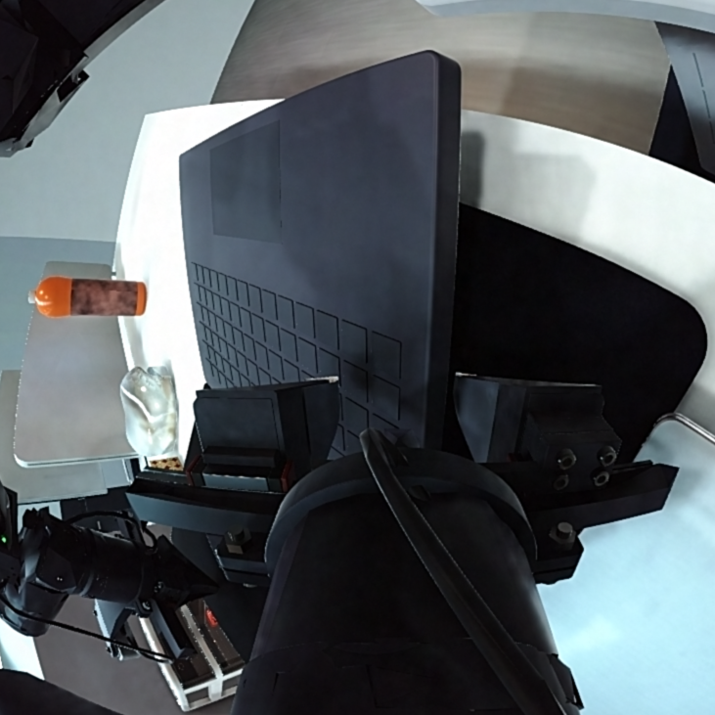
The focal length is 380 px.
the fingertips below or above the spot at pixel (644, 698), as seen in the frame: above
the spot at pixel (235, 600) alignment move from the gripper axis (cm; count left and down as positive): 15, 25
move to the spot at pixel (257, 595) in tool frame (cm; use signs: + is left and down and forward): 12, 22, 3
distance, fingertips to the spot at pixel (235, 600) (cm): 29
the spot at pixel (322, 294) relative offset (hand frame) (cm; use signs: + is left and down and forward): 4, -4, 2
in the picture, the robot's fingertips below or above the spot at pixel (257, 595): above
